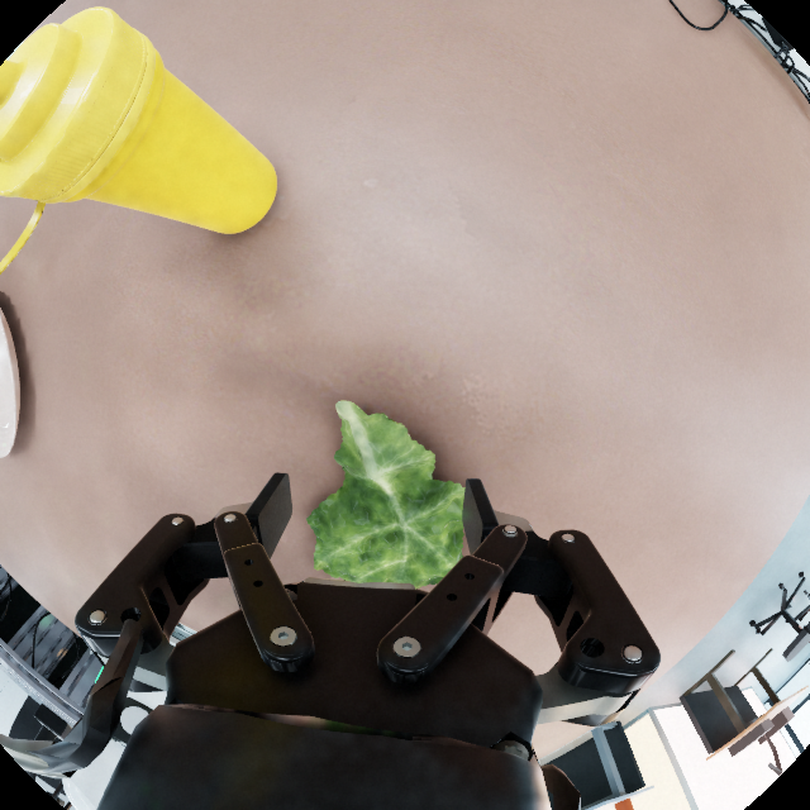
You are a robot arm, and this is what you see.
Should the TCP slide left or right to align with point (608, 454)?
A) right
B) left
A
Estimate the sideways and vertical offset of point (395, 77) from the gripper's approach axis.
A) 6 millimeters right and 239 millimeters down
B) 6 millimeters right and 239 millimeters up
B
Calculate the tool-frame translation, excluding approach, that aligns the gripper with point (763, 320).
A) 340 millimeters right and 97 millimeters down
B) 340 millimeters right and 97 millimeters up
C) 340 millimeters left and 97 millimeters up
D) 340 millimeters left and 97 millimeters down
B
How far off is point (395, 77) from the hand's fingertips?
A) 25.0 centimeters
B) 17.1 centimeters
A
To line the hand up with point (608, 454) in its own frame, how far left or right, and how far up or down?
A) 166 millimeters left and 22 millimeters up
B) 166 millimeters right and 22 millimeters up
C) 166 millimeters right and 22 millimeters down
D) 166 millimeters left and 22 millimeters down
C
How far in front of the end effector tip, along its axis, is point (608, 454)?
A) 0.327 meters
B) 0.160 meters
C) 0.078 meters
C
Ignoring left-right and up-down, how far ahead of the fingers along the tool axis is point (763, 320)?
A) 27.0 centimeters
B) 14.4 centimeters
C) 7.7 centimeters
C
